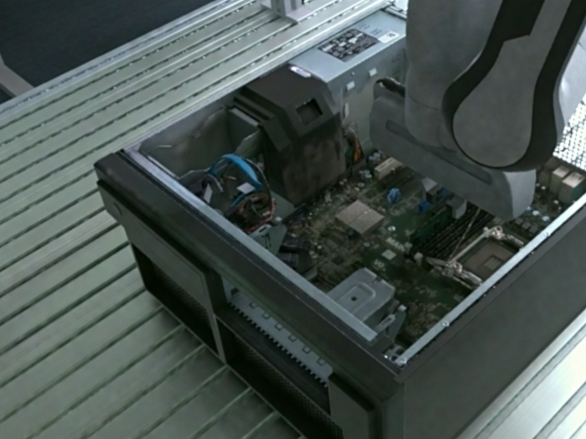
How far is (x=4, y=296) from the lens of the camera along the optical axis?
36.09 inches

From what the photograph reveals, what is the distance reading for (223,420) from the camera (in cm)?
76.3

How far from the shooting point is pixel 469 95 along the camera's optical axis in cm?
59.5

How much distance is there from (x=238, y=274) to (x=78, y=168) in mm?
503

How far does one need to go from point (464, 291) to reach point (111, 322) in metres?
0.395

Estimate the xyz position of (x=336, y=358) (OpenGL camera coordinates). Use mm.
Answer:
(34, -108, -591)

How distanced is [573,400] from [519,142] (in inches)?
12.14

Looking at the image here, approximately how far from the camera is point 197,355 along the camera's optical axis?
0.840 metres

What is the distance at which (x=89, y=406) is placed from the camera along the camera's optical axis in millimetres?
792

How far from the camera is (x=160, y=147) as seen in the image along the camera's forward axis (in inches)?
32.95

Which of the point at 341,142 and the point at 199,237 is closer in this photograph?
the point at 199,237

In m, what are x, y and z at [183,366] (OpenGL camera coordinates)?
(-0.119, -0.159, -0.831)

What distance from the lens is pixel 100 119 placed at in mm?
1164

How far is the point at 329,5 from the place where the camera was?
1.363 metres

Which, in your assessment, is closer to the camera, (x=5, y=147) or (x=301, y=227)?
(x=301, y=227)

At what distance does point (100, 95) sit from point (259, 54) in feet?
0.869

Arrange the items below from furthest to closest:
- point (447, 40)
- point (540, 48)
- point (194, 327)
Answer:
point (194, 327)
point (447, 40)
point (540, 48)

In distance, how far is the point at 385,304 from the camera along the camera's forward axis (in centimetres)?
71.8

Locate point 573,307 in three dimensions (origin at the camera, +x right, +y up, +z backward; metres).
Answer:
(0.292, -0.092, -0.784)

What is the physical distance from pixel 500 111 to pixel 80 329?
0.536m

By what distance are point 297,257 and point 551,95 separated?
11.92 inches

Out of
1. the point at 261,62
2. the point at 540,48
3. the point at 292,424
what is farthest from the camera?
the point at 261,62

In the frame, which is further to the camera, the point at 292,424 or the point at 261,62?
the point at 261,62
